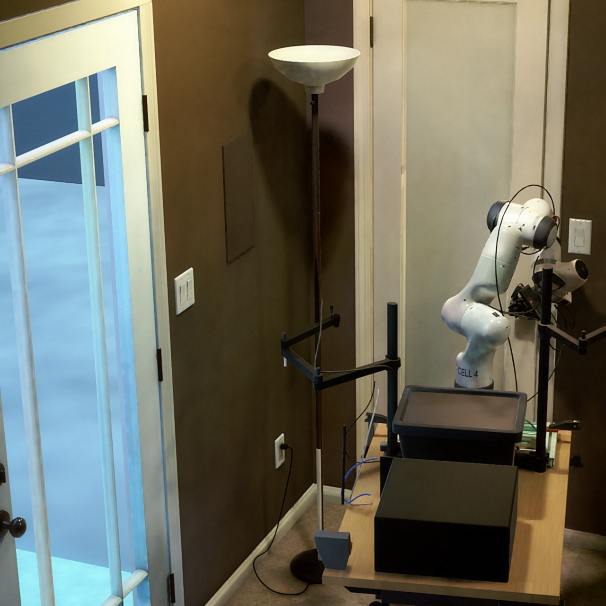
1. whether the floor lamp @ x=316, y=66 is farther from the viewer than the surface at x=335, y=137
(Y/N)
N
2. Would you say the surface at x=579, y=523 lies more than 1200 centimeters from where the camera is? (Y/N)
N
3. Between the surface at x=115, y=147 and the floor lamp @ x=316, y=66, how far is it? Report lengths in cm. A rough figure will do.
77
